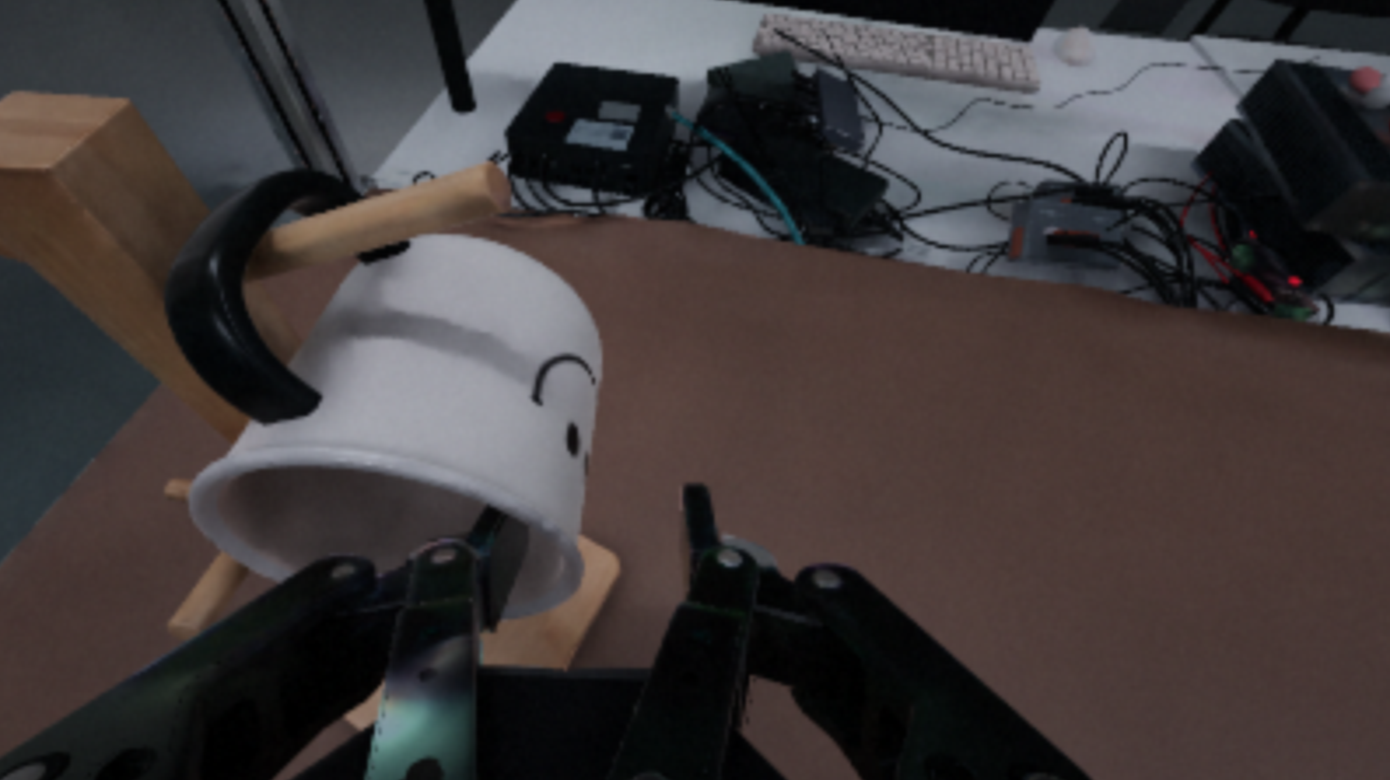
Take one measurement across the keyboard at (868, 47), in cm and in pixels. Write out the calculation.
Physical span: about 42.5 cm
Opposite edges: (756, 32), (1035, 71)
Span in pixels = sqrt((1035 - 756)^2 + (71 - 32)^2) = 282 px
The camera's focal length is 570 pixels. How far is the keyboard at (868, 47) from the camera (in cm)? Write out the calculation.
Depth = focal length * physical span / span in pixels = 570 * 42.5 / 282 = 85.9 cm
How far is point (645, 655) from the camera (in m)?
0.36
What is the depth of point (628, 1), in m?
1.04
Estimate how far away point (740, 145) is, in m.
0.70
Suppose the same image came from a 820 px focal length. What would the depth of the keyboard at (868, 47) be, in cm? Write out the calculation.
Depth = focal length * physical span / span in pixels = 820 * 42.5 / 282 = 123.6 cm
